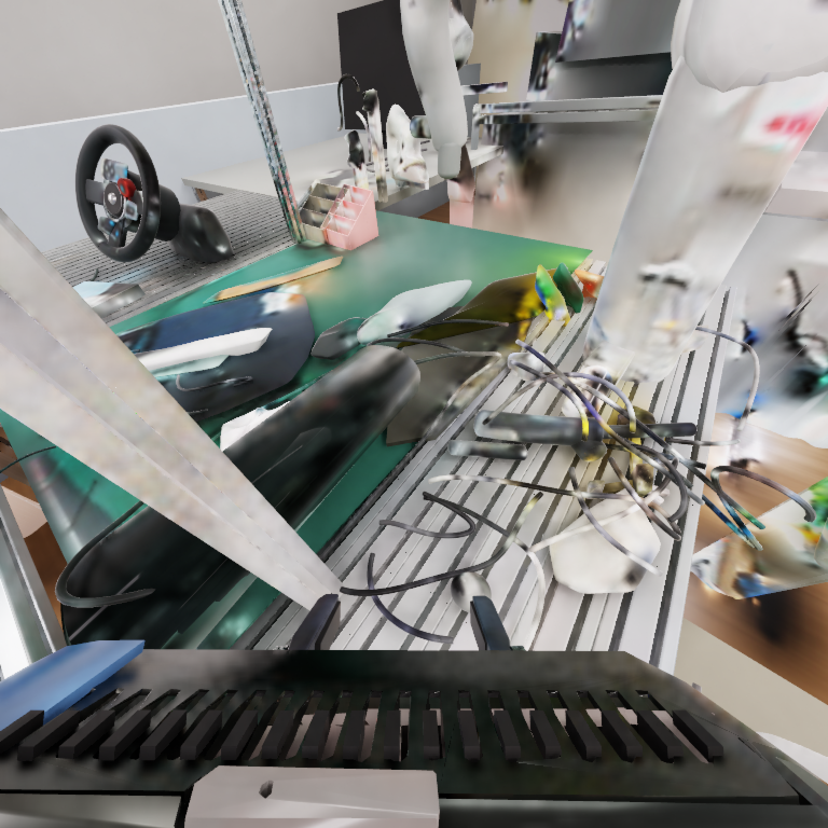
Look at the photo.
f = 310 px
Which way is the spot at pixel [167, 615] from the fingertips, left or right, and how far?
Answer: 15.7 centimetres left
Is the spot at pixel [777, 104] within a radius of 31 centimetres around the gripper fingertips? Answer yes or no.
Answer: no
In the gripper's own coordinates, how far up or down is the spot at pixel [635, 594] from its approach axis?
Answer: 4.3 centimetres down
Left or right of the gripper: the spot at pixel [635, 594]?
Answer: right
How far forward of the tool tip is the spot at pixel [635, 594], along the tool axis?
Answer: 11.3 centimetres
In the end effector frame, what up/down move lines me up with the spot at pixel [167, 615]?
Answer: 2.6 centimetres down
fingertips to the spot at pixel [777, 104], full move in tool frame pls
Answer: 27.9 centimetres right / 34.1 centimetres up / 4.0 centimetres forward
